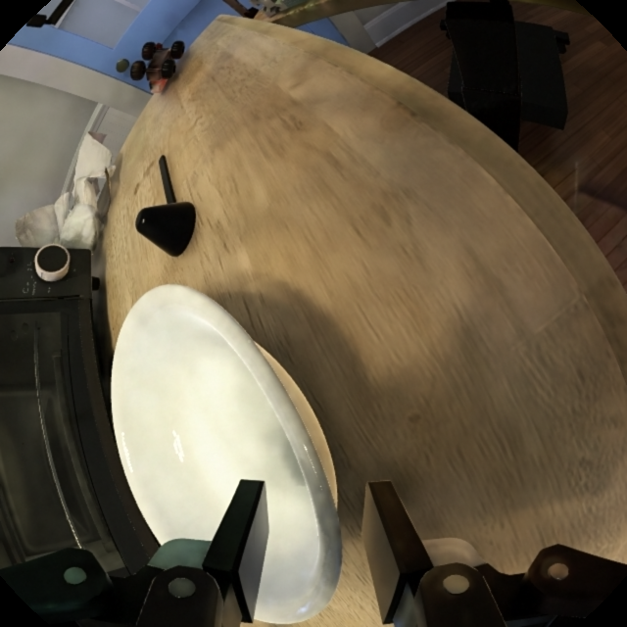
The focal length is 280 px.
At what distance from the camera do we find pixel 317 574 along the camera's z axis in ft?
0.163

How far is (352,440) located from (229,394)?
2.18 inches

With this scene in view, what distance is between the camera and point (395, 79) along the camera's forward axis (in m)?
0.085

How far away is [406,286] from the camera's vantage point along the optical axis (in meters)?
0.082

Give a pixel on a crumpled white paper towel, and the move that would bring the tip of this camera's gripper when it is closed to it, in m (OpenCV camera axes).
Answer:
(33, 231), offset (-0.358, -0.162, 0.151)

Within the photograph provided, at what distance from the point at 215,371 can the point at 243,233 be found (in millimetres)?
64

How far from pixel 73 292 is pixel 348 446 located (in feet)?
0.976

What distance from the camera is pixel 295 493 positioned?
0.093 meters

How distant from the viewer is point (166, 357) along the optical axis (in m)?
0.121

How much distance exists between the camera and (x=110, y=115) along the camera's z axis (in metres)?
0.803

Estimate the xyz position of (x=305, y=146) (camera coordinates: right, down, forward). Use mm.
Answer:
(-4, -72, 106)

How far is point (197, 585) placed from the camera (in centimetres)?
2.7

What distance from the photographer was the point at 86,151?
0.855ft

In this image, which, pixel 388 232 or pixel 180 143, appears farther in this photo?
pixel 180 143

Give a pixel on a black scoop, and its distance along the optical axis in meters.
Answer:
(178, 218), 0.142 meters

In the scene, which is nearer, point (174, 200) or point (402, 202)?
point (402, 202)

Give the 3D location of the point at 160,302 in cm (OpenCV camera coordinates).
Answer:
(-5.3, -0.4, 8.8)

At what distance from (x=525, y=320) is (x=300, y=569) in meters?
0.109
